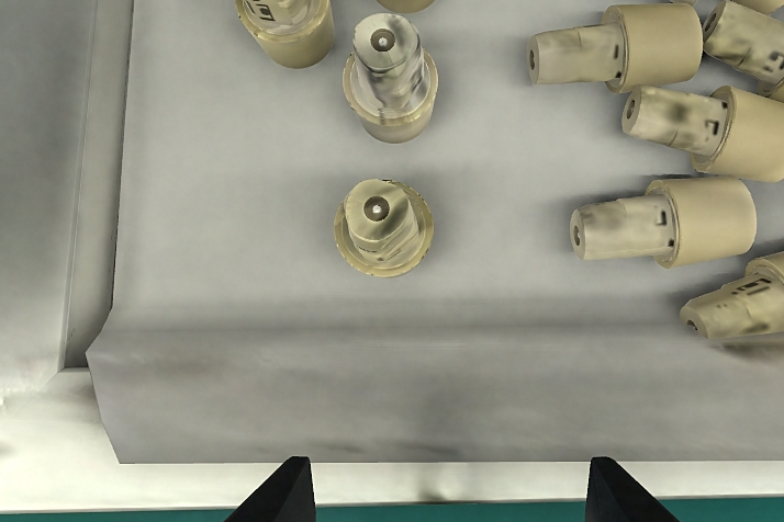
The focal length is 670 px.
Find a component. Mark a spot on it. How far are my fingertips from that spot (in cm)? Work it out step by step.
Where the fingertips would meet: at (449, 487), depth ≈ 10.4 cm
Component: at (675, 222), depth ≈ 15.1 cm
Forward = object depth - fingertip depth = 15.1 - 10.4 = 4.7 cm
Right of the fingertips ≈ 5.2 cm
Down from the fingertips ≈ -4.2 cm
Total distance = sqrt(forward^2 + right^2 + down^2) = sqrt(4.7^2 + 5.2^2 + (-4.2)^2) = 8.2 cm
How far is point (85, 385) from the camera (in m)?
0.147
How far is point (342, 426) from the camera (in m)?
0.137
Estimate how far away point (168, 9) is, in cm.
17.9
